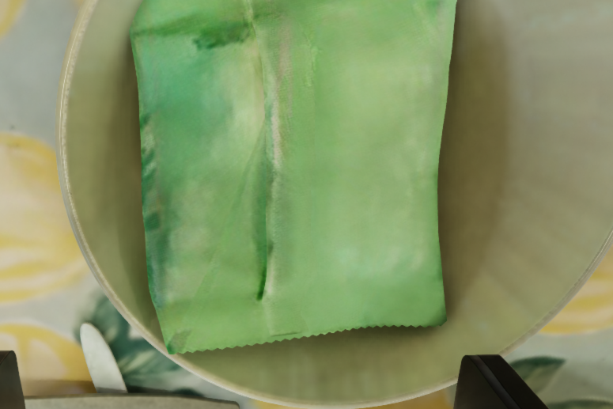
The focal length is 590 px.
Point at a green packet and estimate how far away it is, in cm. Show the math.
Pixel: (263, 185)
Edge pixels: (141, 163), (441, 140)
Apparent span = √((441 - 141)² + (163 - 140)²) = 301 px
Actual span ≈ 8.4 cm
Depth = focal length · actual span / apparent span = 590 · 8.4 / 301 = 16.5 cm
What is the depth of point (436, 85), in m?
0.162
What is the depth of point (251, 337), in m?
0.164
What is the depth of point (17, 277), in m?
0.230
